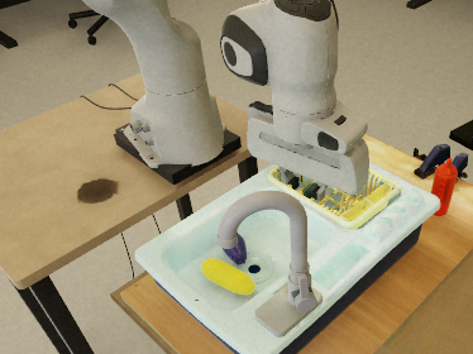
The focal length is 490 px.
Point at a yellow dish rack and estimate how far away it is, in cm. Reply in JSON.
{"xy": [383, 196], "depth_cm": 73.7}
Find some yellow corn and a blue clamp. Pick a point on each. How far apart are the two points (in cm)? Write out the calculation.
Yellow corn: pixel (219, 274), depth ≈ 68.1 cm
Blue clamp: pixel (444, 149), depth ≈ 90.0 cm
Gap across the image ≈ 44.2 cm
Depth gap = 90.0 - 68.1 = 21.9 cm
Total distance = √(gap across the image² + depth gap²) = √(44.2² + 21.9²) = 49.3 cm
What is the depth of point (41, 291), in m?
0.891
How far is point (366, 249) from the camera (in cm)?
67.3
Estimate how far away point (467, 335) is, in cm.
55.2
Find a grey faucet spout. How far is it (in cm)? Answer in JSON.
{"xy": [270, 199], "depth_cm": 46.7}
